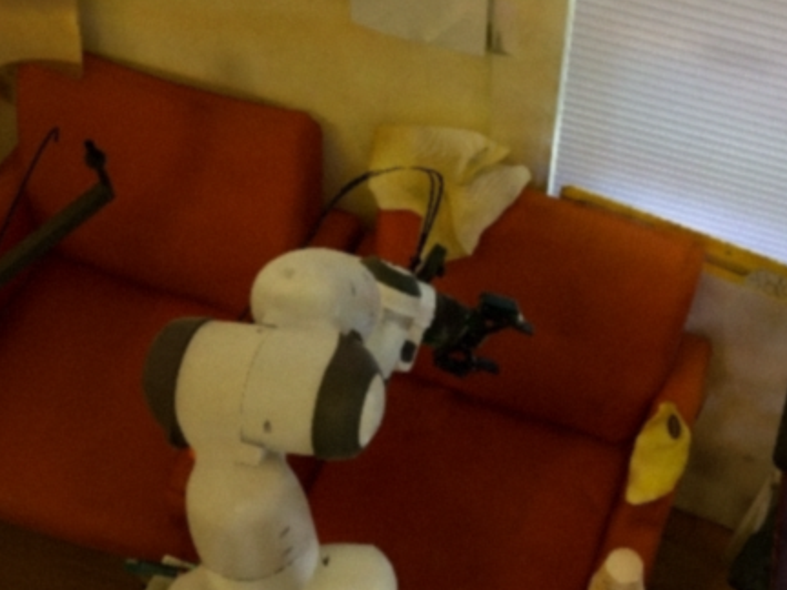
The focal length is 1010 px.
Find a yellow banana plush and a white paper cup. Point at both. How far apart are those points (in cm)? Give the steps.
Yellow banana plush: pixel (664, 434), depth: about 174.5 cm
White paper cup: pixel (614, 578), depth: about 150.5 cm
Difference in the image plane: about 21.4 cm
Depth difference = 174.5 - 150.5 = 24.0 cm
Straight-line distance = sqrt(difference in the image plane^2 + depth difference^2) = sqrt(21.4^2 + 24.0^2) = 32.2 cm
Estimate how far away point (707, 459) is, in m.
2.24
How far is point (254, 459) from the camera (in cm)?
89.2
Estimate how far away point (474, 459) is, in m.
1.93
